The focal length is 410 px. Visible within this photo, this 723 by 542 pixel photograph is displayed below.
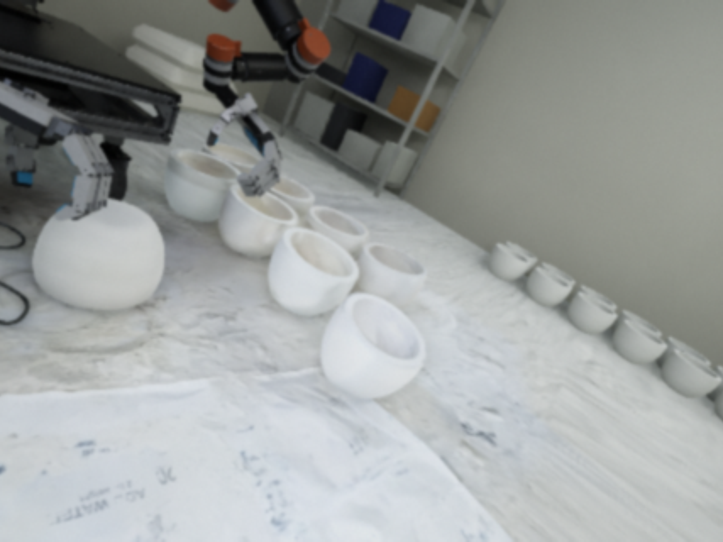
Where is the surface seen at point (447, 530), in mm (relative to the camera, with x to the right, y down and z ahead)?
(150, 453, 714)

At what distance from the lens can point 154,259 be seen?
2.772ft

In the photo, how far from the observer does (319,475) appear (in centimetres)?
69.4

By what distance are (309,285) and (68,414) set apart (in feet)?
1.724

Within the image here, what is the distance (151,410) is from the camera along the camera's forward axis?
2.156 ft

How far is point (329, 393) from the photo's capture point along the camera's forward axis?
87.7 centimetres

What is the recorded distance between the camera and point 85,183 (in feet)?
2.087

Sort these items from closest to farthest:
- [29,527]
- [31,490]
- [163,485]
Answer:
[29,527] → [31,490] → [163,485]

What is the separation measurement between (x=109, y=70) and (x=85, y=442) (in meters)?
0.808

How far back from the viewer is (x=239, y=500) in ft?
1.959

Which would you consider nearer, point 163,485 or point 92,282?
point 163,485

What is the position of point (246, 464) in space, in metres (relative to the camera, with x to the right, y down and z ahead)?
(-0.182, 0.306, 0.650)

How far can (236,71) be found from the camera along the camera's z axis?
111.8 cm

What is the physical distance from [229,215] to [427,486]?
0.849 m

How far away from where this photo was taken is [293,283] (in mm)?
1000

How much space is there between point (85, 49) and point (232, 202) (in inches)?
19.31

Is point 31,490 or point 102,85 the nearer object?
point 31,490
